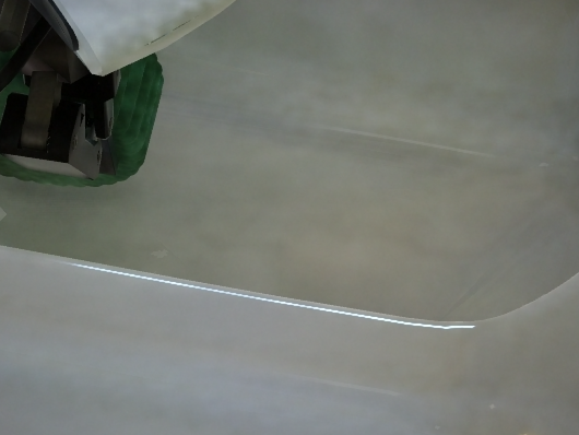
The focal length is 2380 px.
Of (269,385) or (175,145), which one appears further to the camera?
(175,145)

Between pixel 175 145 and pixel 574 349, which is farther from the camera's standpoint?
pixel 175 145

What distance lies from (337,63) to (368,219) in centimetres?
7.9

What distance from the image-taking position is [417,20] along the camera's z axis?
3.302 ft

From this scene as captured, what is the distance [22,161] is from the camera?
2.806ft

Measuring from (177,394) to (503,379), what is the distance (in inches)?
3.37

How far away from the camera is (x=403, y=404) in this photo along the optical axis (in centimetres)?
61.2

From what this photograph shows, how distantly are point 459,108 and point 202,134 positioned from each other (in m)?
0.111

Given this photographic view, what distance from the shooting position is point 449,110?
1021mm

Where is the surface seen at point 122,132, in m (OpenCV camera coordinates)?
(-0.064, -0.033, 0.916)

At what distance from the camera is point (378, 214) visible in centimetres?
98.8

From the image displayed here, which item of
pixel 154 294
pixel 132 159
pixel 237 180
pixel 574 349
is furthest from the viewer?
pixel 237 180

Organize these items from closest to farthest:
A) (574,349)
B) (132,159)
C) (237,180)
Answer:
(574,349) → (132,159) → (237,180)

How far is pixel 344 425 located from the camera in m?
0.614

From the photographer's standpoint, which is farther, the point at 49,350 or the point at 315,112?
the point at 315,112

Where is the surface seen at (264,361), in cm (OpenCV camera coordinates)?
(-0.6, 3.8, 62.4)

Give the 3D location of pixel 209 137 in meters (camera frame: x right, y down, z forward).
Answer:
(-0.035, -0.035, 1.028)

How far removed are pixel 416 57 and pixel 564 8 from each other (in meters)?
0.069

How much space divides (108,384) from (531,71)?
0.420 m

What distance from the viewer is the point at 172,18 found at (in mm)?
735

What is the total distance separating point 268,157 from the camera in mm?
1017

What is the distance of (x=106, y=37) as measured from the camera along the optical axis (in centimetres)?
72.9
